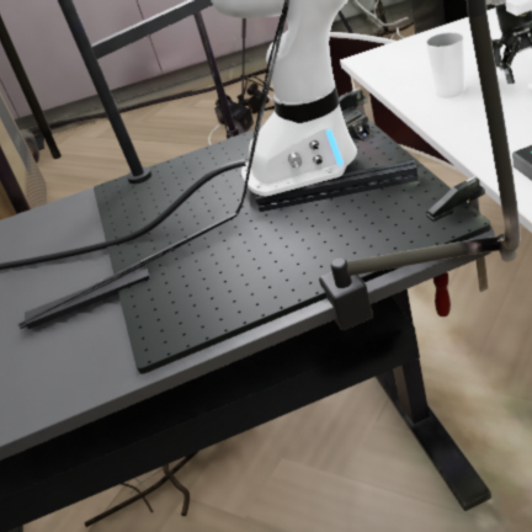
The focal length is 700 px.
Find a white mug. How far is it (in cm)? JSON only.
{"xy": [446, 48], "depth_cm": 155.9}
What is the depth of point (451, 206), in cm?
118.8
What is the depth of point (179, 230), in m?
1.317
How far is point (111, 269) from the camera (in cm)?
128.1
